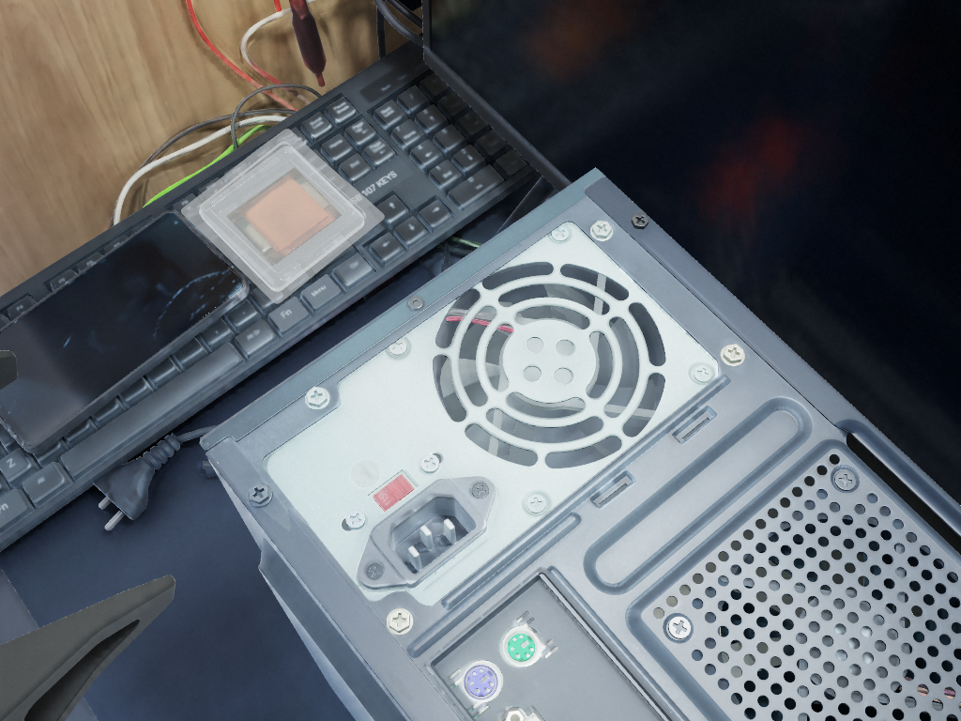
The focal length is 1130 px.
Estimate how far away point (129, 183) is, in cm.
72.2
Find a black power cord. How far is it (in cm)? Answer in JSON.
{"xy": [134, 481], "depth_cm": 63.1}
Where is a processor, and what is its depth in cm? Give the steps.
Pixel: (262, 202)
Opposite edges: (228, 258), (335, 171)
Size in pixels = sqrt((335 - 228)**2 + (258 - 171)**2) = 138 px
Actual size ~ 8.5 cm
Distance = focal length * actual size / size in pixels = 1130 * 8.5 / 138 = 69.6 cm
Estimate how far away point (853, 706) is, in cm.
31.8
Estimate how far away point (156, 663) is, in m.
0.606
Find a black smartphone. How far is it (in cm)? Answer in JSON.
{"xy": [145, 314], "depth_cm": 65.2}
